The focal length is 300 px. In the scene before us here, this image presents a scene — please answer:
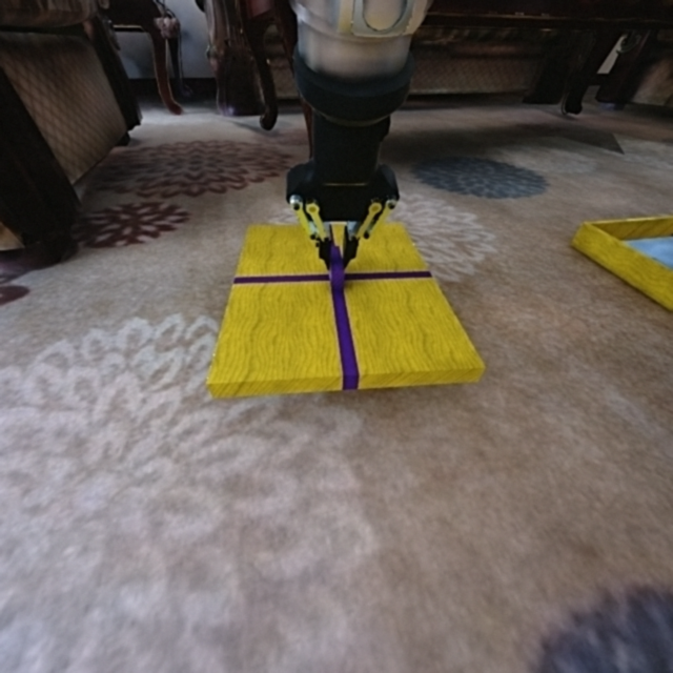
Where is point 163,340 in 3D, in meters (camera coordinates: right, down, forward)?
(-0.220, 0.005, 0.385)

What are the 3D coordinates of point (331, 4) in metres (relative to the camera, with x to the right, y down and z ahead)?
(-0.002, -0.140, 0.128)

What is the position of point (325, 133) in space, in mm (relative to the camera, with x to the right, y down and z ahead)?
(-7, -128, 191)

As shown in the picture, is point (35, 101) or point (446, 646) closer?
point (446, 646)

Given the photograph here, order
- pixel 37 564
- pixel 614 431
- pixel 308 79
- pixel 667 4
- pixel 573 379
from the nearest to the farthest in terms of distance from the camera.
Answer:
pixel 308 79, pixel 37 564, pixel 614 431, pixel 573 379, pixel 667 4

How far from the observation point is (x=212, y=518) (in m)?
0.242

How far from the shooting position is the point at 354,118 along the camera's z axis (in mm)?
168

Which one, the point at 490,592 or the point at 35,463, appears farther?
the point at 35,463

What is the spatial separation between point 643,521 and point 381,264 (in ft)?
1.106

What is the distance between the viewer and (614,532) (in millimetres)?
238

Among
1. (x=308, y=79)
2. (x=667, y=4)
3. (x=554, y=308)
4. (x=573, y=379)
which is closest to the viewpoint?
(x=308, y=79)

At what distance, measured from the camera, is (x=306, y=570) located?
219mm

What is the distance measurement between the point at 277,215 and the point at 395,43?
552mm

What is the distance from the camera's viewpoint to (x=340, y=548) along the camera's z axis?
0.749 ft

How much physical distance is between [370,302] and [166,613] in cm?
29.5

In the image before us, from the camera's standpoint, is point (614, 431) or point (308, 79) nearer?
point (308, 79)

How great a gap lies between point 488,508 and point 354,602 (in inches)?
4.99

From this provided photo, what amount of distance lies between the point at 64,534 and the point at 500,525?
33.9 centimetres

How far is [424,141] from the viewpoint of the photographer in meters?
1.179

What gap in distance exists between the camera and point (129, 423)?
0.301 metres

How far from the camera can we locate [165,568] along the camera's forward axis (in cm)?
21.9

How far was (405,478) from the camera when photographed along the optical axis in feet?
0.870

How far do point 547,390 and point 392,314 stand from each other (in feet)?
0.639
